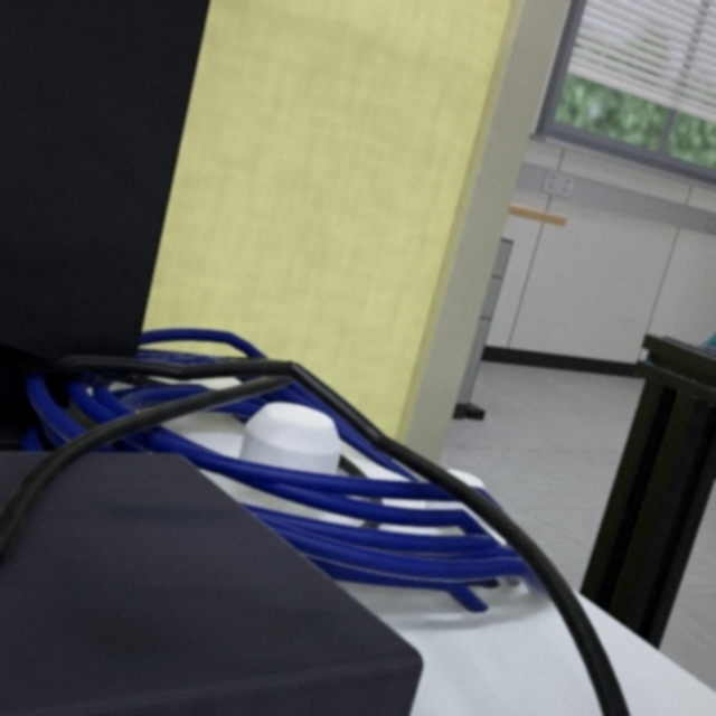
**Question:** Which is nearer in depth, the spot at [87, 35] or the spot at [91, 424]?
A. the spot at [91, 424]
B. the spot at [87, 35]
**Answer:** B

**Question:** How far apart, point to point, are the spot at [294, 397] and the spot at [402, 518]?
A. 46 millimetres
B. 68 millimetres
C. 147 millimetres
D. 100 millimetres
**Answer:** C

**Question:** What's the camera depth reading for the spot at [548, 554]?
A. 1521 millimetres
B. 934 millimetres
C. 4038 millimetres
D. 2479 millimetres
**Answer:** D

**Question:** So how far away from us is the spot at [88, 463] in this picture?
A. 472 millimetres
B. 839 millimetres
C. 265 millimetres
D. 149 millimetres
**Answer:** C

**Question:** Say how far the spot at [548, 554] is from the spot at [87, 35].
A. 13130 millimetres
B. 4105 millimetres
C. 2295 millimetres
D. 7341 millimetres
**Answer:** C

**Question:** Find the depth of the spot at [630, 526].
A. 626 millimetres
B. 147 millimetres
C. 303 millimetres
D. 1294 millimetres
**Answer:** A

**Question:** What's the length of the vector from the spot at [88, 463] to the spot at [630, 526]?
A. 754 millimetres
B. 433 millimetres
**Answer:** B

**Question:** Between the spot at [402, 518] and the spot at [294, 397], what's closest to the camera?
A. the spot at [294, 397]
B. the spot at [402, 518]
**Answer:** B

